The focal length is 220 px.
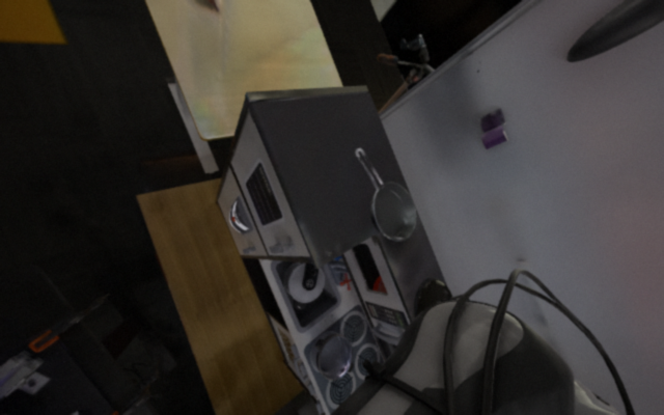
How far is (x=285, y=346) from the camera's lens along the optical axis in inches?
39.96

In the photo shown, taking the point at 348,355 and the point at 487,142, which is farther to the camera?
the point at 348,355

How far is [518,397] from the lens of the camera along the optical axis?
11.4cm

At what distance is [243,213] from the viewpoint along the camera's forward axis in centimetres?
64.7

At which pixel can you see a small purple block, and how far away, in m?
(500, 137), 0.575 m

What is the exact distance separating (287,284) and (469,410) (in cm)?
65.2

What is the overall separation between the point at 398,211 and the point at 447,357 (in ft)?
1.274

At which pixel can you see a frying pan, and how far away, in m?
(398, 212), 0.496 m

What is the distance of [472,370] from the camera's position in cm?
12.6

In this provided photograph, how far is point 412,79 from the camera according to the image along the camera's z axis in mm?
942

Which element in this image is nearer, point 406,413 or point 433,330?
point 406,413

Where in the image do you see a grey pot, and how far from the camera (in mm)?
(331,350), 742 mm

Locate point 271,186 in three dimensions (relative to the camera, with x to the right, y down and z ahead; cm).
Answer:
(-11.6, -4.1, 42.2)

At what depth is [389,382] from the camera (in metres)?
0.127

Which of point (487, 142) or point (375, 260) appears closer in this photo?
point (375, 260)

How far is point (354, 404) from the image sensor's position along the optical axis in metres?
0.121

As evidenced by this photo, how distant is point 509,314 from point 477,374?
0.221 ft

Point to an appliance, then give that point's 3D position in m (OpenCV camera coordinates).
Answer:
(249, 144), at (-0.164, -0.125, 0.441)

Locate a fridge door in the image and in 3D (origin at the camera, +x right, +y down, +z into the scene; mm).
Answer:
[233, 219], at (-305, 37, 687)

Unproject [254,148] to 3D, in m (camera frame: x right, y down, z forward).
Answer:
(-0.149, -0.113, 0.426)

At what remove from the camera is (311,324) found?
0.724 metres

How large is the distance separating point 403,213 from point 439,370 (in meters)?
0.395
